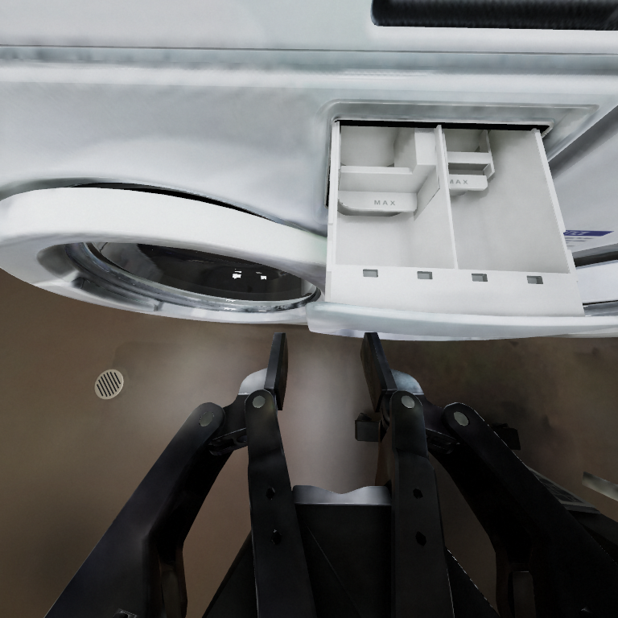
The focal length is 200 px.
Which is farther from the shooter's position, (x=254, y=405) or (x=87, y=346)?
(x=87, y=346)

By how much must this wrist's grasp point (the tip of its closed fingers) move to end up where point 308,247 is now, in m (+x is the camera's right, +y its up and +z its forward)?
(-0.010, 0.083, 0.083)

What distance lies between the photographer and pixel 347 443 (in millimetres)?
853

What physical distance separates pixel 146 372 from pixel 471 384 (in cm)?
145.0

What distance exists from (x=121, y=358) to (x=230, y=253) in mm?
1116

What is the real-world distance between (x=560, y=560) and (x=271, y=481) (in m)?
0.075

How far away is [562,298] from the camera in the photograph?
96 mm

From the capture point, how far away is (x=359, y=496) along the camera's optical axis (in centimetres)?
6.2

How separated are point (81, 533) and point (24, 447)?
434 millimetres

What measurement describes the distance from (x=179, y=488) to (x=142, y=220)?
7.49 inches

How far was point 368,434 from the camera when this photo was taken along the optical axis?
2.518 ft

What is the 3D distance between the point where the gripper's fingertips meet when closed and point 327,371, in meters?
0.833

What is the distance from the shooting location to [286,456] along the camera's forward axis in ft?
2.772

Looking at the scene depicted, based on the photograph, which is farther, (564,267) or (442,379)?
(442,379)

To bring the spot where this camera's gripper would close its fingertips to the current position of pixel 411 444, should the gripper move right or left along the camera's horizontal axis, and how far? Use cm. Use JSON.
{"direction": "right", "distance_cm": 2.6}

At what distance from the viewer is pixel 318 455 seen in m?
0.844

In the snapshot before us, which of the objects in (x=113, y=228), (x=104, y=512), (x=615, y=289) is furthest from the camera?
(x=104, y=512)

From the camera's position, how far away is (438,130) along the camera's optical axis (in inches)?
4.72

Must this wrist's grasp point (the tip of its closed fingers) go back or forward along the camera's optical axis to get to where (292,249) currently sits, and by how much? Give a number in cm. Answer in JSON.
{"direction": "forward", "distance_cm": 7.6}

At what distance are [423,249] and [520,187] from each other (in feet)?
0.224

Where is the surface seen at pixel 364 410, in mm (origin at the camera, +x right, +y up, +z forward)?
(237, -438, 880)

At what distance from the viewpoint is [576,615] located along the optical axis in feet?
0.147

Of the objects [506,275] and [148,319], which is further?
[148,319]

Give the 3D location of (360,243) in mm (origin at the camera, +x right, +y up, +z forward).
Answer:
(40, 52, 161)

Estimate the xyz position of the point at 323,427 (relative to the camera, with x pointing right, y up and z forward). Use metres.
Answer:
(0.063, -0.503, 0.867)

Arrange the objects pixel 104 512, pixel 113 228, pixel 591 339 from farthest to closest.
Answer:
pixel 591 339 > pixel 104 512 > pixel 113 228

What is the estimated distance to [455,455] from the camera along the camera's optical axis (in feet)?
0.285
